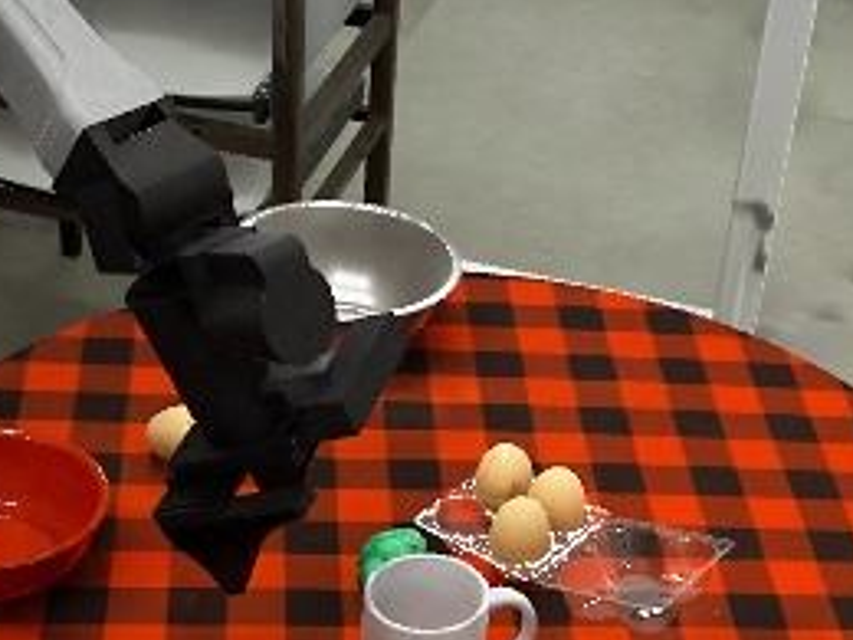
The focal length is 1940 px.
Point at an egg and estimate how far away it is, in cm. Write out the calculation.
Position in the image: (513, 539)
Edges: (520, 496), (520, 563)
Apparent span = 563 - 496 = 67 px
Actual span ≈ 4.9 cm
Depth = focal length × actual span / apparent span = 1940 × 4.9 / 67 = 141.9 cm
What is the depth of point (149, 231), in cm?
107.2
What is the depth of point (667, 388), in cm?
167.3
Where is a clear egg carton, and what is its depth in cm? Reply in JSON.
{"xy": [602, 546], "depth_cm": 144.7}
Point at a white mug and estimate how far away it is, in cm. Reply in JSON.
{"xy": [447, 598], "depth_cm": 130.9}
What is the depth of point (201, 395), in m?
1.13
